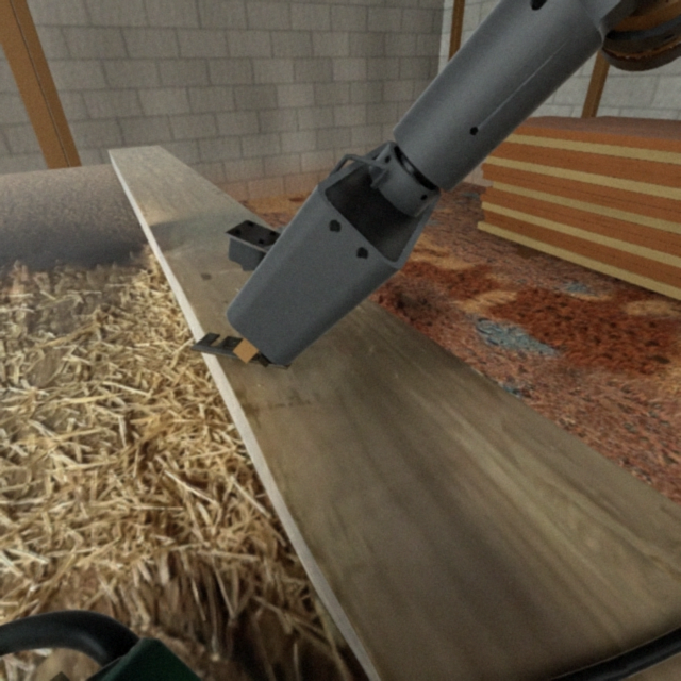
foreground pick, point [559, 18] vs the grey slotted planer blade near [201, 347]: point [559, 18]
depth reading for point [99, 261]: 70cm
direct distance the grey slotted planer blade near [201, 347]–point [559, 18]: 28cm
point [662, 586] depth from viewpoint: 18cm
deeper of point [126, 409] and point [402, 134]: point [126, 409]
